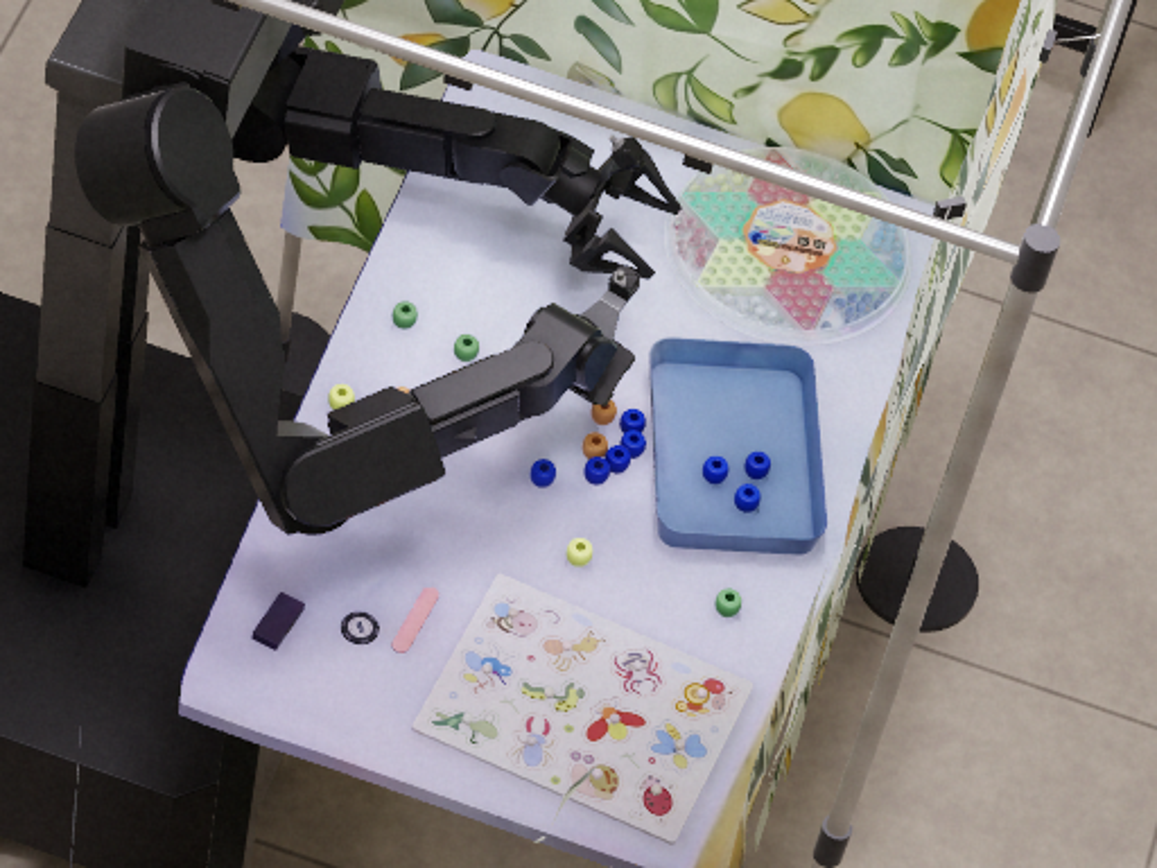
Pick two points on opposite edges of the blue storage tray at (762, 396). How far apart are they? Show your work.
Physical size: about 18.0 cm
Opposite edges: (653, 450), (819, 442)
Size in the image = sqrt((819 - 653)^2 + (450 - 442)^2) = 166 px
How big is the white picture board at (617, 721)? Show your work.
Physical size: about 29.2 cm
Opposite edges: (454, 650), (714, 764)
Size in the image = sqrt((714 - 454)^2 + (764 - 650)^2) = 284 px
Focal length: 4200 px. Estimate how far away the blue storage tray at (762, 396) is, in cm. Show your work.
Distance from the camera = focal length * physical size / size in the image = 4200 * 18.0 / 166 = 455.4 cm
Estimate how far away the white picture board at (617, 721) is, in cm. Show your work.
Distance from the camera = focal length * physical size / size in the image = 4200 * 29.2 / 284 = 431.8 cm
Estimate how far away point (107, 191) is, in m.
4.073
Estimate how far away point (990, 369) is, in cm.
338.1
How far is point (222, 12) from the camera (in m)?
4.156
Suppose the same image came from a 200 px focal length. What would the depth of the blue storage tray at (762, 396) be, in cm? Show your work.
Distance from the camera = focal length * physical size / size in the image = 200 * 18.0 / 166 = 21.7 cm
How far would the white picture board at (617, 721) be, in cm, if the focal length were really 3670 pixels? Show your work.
Distance from the camera = focal length * physical size / size in the image = 3670 * 29.2 / 284 = 377.3 cm
